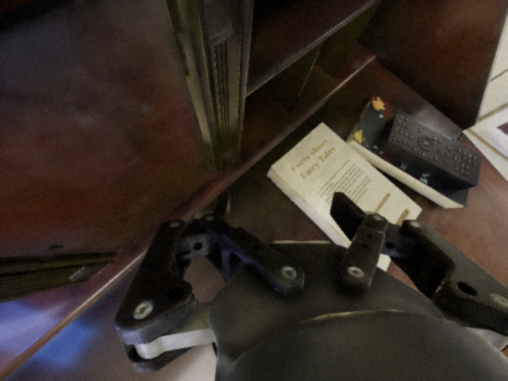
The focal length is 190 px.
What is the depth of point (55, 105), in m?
0.078
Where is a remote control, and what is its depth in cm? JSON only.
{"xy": [456, 162], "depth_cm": 27.6}
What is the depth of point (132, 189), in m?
0.159
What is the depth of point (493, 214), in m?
0.343
